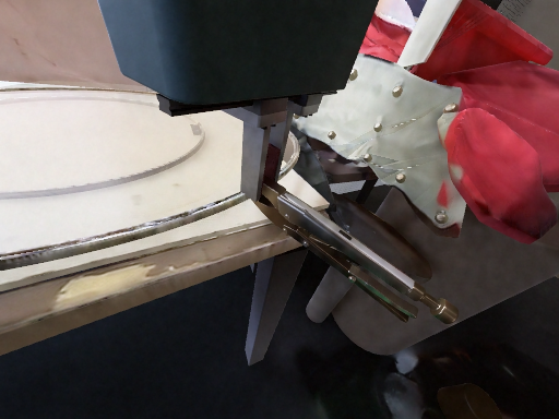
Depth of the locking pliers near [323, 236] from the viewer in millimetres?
144 mm
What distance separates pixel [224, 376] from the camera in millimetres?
532 mm
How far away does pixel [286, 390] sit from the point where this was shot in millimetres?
532 mm
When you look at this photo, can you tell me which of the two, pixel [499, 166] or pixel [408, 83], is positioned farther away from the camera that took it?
pixel [408, 83]
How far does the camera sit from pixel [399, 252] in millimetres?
354 mm
